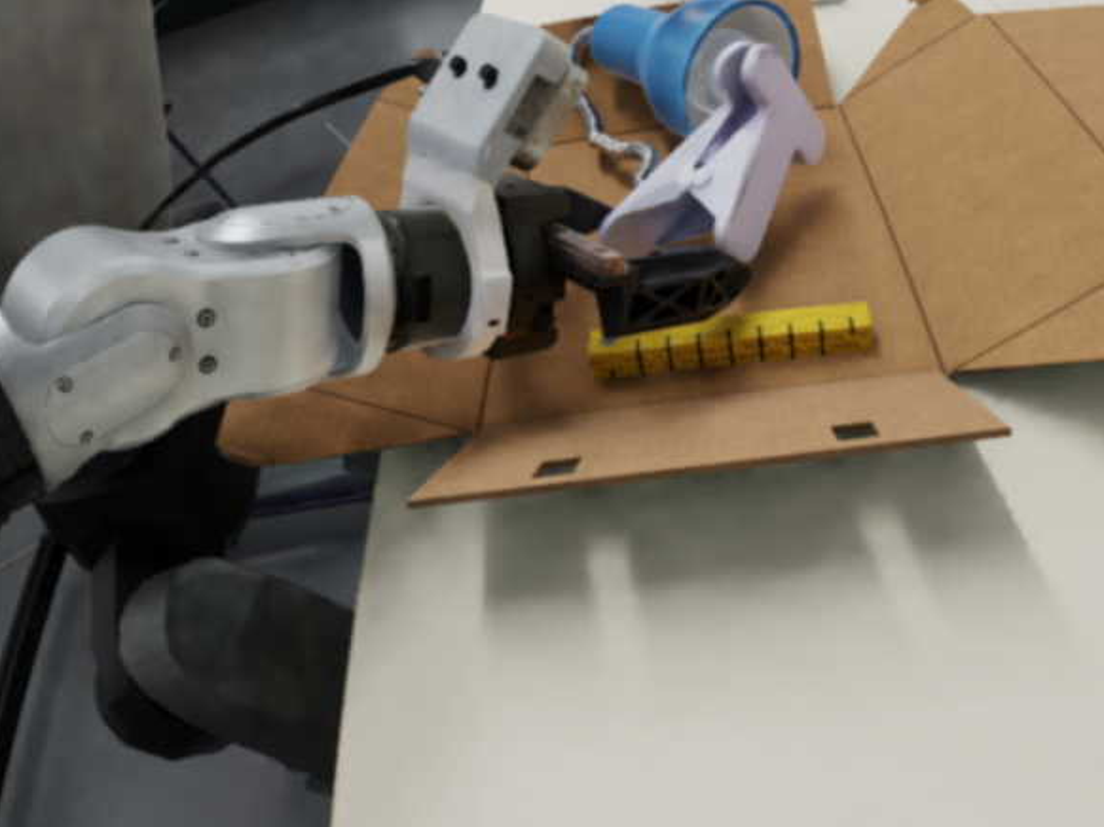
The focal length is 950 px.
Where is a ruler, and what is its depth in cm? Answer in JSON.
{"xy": [835, 332], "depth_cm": 36.1}
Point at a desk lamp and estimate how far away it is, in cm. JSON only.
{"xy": [744, 93], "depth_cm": 40.1}
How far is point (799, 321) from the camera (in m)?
0.366
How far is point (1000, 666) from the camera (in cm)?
26.8
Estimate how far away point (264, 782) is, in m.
1.127
